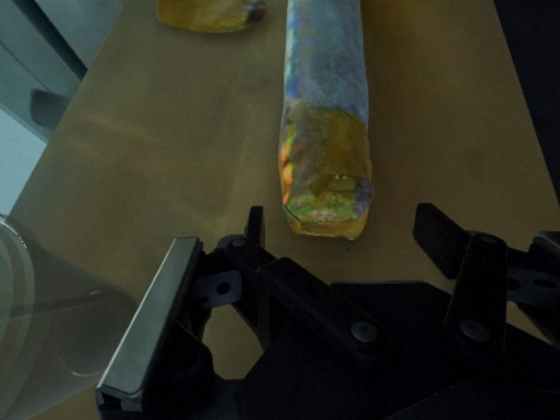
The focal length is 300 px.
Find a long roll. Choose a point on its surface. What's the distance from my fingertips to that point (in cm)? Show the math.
Where the fingertips would meet: pixel (336, 211), depth ~ 16.9 cm
Long roll: pixel (314, 22), depth ~ 26.3 cm
Ahead = object depth - fingertip depth = 26.3 - 16.9 = 9.4 cm
Right of the fingertips ~ -0.1 cm
Down from the fingertips ~ -15.8 cm
Straight-line distance = sqrt(ahead**2 + right**2 + down**2) = sqrt(9.4**2 + (-0.1)**2 + (-15.8)**2) = 18.4 cm
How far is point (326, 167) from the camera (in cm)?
19.6
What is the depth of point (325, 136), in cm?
20.9
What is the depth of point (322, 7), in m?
0.273
